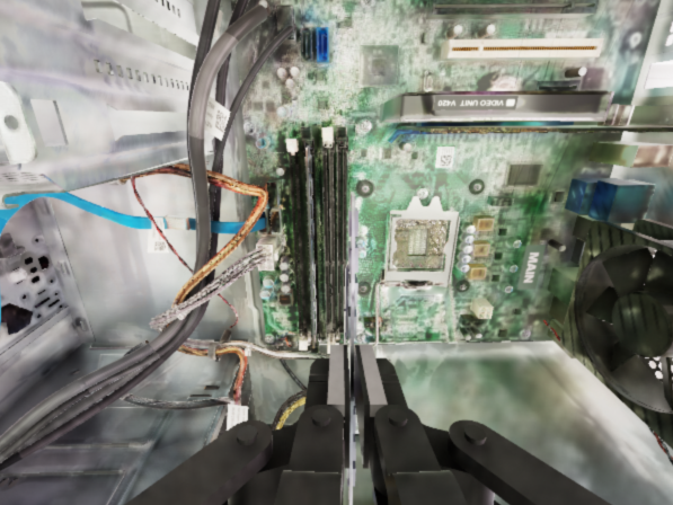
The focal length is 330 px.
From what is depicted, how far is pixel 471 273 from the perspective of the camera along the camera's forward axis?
0.785 ft

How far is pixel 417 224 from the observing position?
9.04 inches

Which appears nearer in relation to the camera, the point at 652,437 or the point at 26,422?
the point at 26,422

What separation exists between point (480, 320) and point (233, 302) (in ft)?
0.632

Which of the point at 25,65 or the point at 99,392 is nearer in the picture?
the point at 25,65

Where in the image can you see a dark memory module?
(353, 227)

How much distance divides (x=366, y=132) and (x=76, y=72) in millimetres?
148

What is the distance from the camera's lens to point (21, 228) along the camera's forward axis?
22.2 cm

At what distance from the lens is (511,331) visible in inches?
10.58

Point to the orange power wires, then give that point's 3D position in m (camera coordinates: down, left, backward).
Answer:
(180,297), at (0.026, 0.090, -0.191)

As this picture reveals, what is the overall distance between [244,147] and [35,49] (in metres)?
0.133

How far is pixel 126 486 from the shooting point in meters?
0.166

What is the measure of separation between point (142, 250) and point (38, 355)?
0.100 m

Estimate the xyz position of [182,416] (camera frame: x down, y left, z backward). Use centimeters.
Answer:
(10.2, 9.6, -20.7)

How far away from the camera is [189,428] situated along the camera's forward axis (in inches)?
7.81

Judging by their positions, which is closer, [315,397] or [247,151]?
[315,397]

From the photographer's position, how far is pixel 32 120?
0.081m

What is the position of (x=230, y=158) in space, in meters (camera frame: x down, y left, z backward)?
(-0.063, 0.071, -0.222)

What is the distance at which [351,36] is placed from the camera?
0.189m
